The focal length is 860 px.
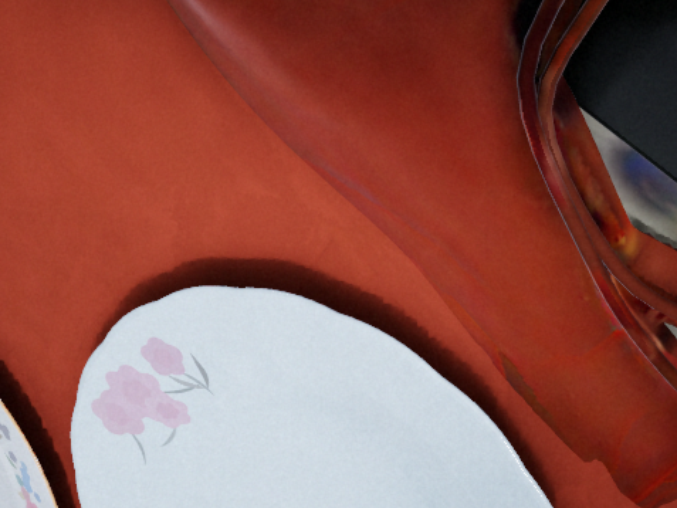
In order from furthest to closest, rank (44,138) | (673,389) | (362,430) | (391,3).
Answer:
(44,138) → (362,430) → (673,389) → (391,3)

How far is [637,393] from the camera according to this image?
0.651 ft

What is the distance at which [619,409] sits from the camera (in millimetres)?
202

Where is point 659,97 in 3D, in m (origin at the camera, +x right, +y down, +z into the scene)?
(0.064, -0.031, 0.172)

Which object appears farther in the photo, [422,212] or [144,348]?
[144,348]

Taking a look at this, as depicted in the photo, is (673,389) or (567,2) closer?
(567,2)

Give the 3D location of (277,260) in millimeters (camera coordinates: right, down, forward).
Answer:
(-17, 2, 238)

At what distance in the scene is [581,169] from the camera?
182 millimetres

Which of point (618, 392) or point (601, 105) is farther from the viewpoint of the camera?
point (618, 392)

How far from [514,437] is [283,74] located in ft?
0.356

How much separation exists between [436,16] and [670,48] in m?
0.046

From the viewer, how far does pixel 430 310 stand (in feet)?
0.720

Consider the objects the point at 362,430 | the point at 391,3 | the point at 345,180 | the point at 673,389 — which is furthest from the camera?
the point at 362,430

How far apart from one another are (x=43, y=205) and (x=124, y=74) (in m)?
0.060

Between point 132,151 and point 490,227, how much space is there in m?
0.112

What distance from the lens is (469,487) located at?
21.8 centimetres

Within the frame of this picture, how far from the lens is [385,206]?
0.692 ft

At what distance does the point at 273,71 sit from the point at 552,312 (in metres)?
0.085

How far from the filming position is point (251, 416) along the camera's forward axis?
0.845ft

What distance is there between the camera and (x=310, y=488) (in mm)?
258

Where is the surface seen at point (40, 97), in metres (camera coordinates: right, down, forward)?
(-0.090, -0.047, 0.259)

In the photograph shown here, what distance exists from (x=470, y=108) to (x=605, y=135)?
32 millimetres

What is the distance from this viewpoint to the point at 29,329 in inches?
11.88
